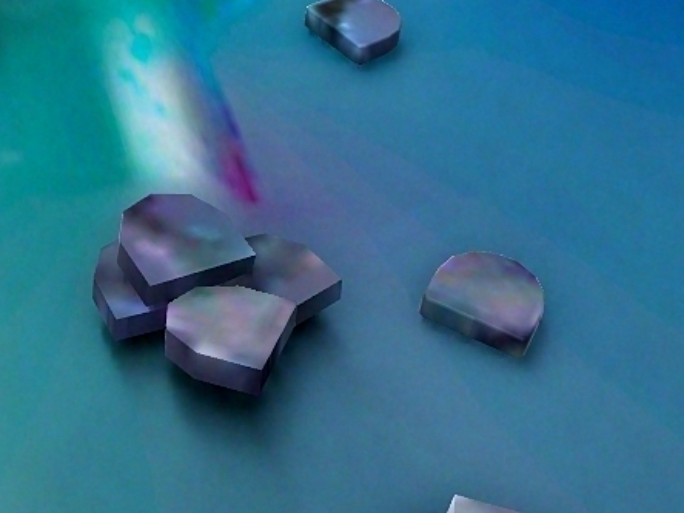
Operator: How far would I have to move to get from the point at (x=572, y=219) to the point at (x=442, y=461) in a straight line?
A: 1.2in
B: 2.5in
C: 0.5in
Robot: B: 2.5in
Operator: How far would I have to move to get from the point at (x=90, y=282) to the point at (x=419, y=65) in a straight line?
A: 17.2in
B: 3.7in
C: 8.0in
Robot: B: 3.7in
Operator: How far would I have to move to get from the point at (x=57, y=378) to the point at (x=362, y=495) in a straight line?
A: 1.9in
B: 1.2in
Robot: A: 1.9in
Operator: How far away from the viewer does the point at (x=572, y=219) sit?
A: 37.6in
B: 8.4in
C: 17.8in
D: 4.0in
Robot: B: 8.4in
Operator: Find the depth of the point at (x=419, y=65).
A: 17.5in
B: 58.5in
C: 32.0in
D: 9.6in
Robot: D: 9.6in
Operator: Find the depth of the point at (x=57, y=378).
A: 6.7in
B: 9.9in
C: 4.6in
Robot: A: 6.7in
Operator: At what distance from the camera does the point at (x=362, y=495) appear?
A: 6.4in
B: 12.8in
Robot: A: 6.4in
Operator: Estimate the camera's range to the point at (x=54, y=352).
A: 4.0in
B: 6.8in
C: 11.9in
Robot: B: 6.8in
